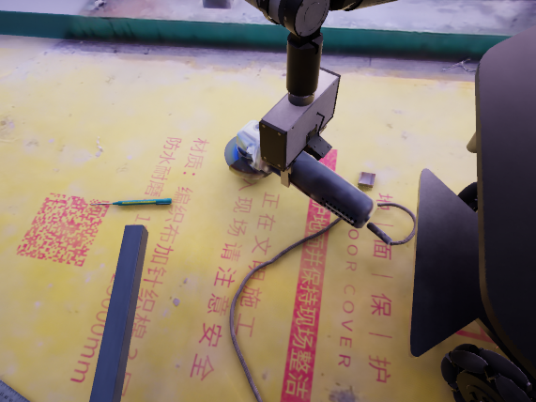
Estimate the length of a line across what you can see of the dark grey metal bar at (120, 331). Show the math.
Physical span ≈ 3.7 cm
Edges: (104, 328), (131, 334)
Span in the image = √((131 - 104)² + (334 - 328)²) = 28 px
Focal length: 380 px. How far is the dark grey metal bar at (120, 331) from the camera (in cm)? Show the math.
Distance from the camera = focal length · physical span / span in the image = 380 · 3.7 / 28 = 50.2 cm
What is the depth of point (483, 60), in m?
0.402
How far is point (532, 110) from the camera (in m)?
0.361
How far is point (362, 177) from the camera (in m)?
0.718
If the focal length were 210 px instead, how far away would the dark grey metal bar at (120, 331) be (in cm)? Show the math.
Distance from the camera = focal length · physical span / span in the image = 210 · 3.7 / 28 = 27.8 cm
